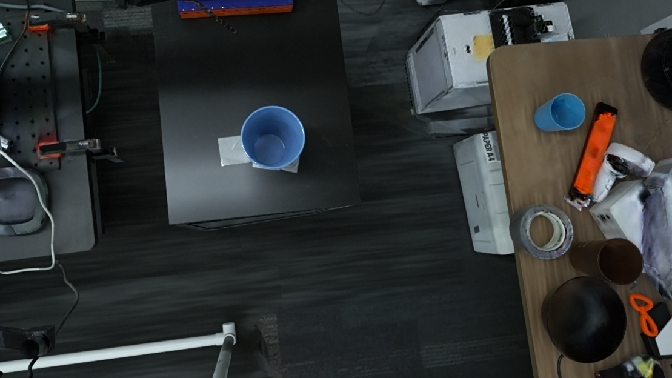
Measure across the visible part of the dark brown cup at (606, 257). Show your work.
Actual span ~ 8.3 cm
Edges: (606, 238), (606, 280)
Span in the image = 280 - 238 = 42 px
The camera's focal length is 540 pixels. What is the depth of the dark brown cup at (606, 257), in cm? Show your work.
Depth = focal length * actual span / span in the image = 540 * 8.3 / 42 = 106.7 cm
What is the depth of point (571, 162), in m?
1.187
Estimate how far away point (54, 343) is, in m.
0.591
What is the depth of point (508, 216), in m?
1.696
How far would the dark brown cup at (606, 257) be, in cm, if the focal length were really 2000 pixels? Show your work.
Depth = focal length * actual span / span in the image = 2000 * 8.3 / 42 = 395.2 cm
